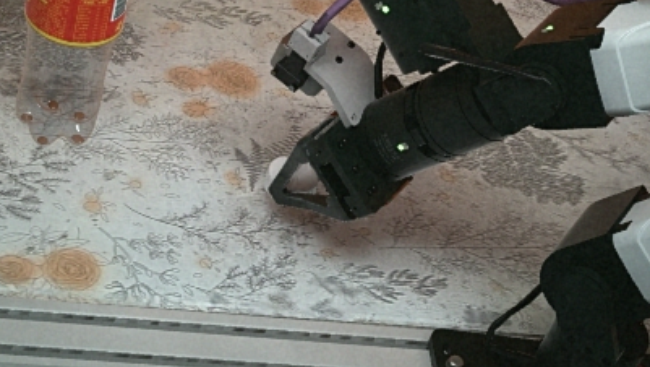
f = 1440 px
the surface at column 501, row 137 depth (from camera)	92.7 centimetres
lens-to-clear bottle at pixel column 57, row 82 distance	101.8 centimetres
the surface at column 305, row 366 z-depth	97.2 centimetres
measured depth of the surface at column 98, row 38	99.3 centimetres
